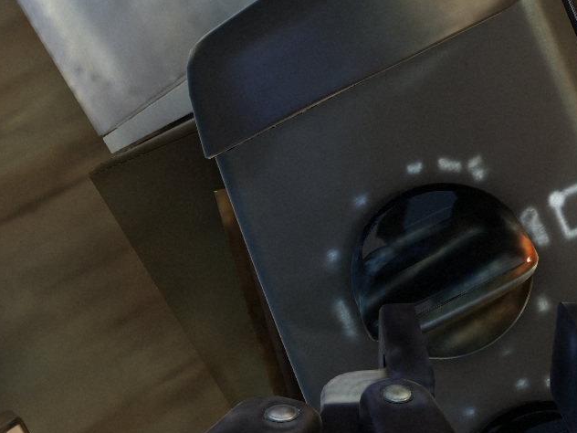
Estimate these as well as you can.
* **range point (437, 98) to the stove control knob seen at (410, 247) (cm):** 4.3
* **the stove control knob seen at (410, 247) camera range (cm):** 22.4
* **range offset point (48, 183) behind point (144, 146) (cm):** 51.1
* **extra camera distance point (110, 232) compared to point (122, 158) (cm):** 44.9
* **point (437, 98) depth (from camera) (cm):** 22.2
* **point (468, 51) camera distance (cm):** 21.9
